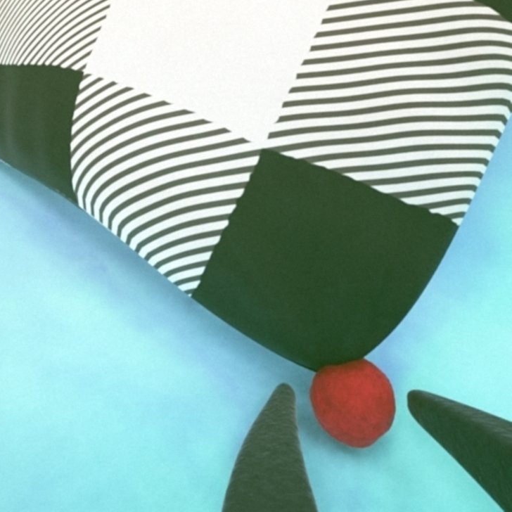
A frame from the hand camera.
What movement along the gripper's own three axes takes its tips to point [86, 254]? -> Left by 0.128 m / up by 0.053 m / forward by 0.052 m
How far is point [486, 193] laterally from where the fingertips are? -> Right by 0.095 m
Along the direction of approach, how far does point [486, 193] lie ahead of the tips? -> Around 0.070 m
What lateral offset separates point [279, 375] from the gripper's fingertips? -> Left by 0.025 m
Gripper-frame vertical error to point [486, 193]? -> Up by 0.087 m
